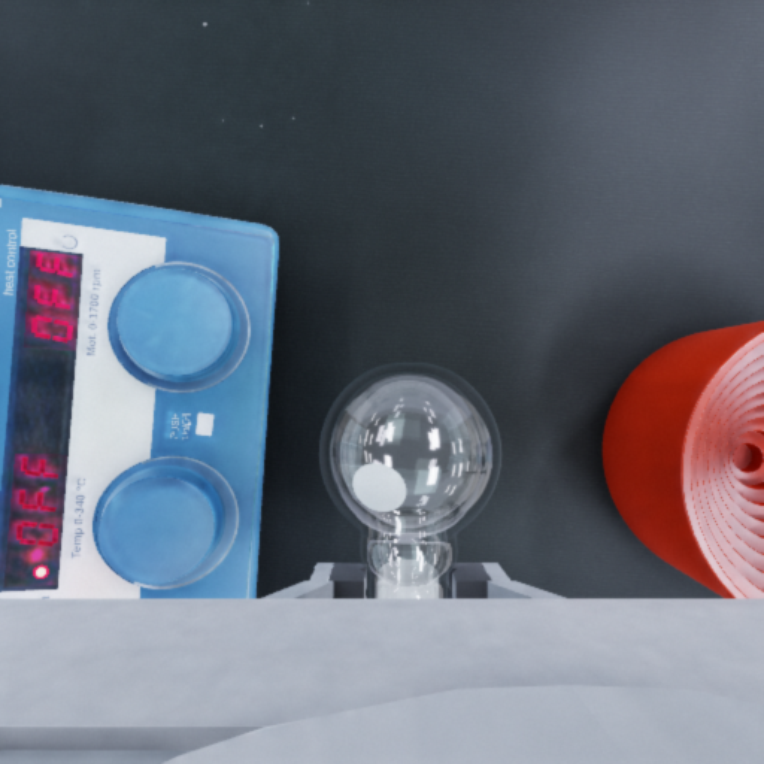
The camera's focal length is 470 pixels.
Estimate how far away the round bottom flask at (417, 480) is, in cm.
11.8
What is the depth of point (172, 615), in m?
0.08
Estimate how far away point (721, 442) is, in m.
0.16
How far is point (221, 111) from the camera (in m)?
0.19
